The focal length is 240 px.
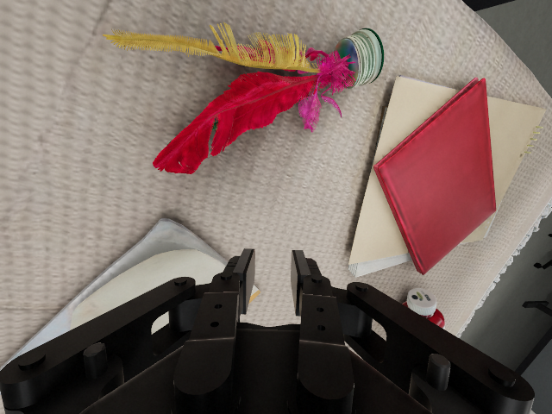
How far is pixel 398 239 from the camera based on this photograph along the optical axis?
0.333m

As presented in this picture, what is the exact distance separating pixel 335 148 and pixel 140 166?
0.608ft

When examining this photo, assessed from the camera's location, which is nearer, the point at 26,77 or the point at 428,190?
the point at 26,77

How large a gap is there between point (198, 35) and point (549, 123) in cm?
52.6

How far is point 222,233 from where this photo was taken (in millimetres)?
248

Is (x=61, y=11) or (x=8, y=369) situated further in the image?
(x=61, y=11)

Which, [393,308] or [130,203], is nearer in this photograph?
[393,308]

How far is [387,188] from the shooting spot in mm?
272

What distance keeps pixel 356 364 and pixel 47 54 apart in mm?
233

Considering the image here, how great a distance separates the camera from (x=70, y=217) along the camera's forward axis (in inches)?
7.62

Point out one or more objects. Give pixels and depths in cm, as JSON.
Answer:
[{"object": "red book", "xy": [449, 145], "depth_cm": 28.0}, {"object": "beige stationery", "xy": [405, 104], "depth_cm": 25.1}, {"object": "feathered shuttlecock", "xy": [254, 103], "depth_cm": 17.0}]

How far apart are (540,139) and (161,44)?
549 mm

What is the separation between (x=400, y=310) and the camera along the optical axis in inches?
3.49

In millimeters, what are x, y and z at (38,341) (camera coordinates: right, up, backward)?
(-201, -114, -207)

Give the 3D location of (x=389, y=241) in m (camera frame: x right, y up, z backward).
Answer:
(0.152, -0.047, -0.327)

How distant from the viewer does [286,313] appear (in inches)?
13.02

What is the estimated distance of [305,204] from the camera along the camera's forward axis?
27.2cm

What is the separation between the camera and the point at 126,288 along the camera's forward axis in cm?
21.2
